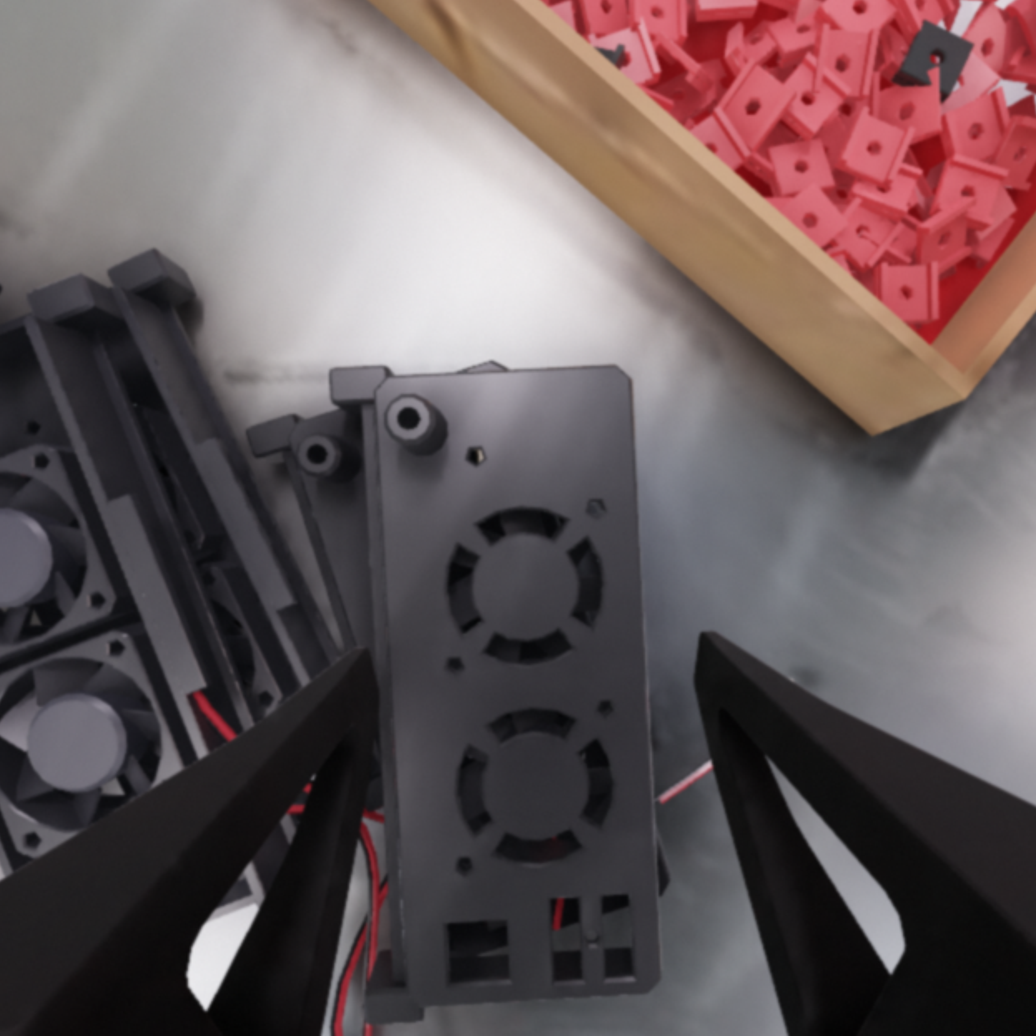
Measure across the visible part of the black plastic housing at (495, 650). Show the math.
Actual size: about 13.5 cm
Edges: (480, 371), (515, 1002)
Size in pixels = sqrt((515 - 480)^2 + (1002 - 371)^2) = 632 px
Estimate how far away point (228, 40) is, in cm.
15.1
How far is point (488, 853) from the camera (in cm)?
12.3
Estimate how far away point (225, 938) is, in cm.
15.3
